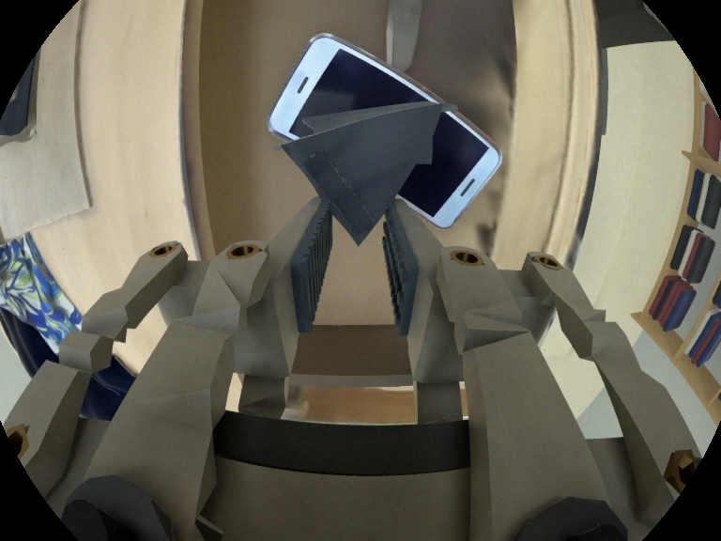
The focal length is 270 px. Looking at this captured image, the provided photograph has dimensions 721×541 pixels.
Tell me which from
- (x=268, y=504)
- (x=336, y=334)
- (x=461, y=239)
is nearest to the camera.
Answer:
(x=268, y=504)

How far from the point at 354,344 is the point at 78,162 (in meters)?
0.277

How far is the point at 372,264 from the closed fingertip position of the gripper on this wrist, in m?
0.133

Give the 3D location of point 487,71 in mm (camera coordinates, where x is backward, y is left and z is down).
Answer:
(-152, -99, -154)

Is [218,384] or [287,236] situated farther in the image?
[287,236]

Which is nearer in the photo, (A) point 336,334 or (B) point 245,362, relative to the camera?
(B) point 245,362

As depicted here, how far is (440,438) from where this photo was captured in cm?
2.1

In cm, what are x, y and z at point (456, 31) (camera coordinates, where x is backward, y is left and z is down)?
(-13.7, -7.3, -18.1)

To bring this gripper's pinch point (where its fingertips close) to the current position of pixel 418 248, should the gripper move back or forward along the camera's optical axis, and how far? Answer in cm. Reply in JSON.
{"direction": "back", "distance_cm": 4.4}

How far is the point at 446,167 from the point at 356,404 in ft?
0.856

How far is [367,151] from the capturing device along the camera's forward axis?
87mm

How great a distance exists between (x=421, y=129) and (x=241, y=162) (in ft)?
0.539

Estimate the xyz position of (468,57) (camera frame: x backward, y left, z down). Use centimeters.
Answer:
(-14.8, -8.3, -16.2)

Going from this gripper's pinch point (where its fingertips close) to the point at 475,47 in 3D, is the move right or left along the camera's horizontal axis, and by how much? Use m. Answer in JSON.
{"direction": "right", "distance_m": 0.089}

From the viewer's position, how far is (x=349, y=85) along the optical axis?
14.7cm

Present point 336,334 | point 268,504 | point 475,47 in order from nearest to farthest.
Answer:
point 268,504, point 475,47, point 336,334

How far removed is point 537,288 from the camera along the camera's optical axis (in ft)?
0.131

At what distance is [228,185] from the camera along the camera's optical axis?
0.200 metres

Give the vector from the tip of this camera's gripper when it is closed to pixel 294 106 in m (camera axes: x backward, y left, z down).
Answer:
(-0.052, 0.044, -0.093)

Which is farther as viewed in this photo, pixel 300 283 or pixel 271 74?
pixel 271 74

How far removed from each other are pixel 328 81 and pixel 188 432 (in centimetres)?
18.8

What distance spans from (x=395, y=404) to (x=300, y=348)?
134mm

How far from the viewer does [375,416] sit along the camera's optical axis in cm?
26.7

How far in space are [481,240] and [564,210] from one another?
0.084 metres

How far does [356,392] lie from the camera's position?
30.4cm

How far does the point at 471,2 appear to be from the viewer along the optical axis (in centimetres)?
12.2

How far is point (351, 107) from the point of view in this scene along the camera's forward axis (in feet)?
0.511
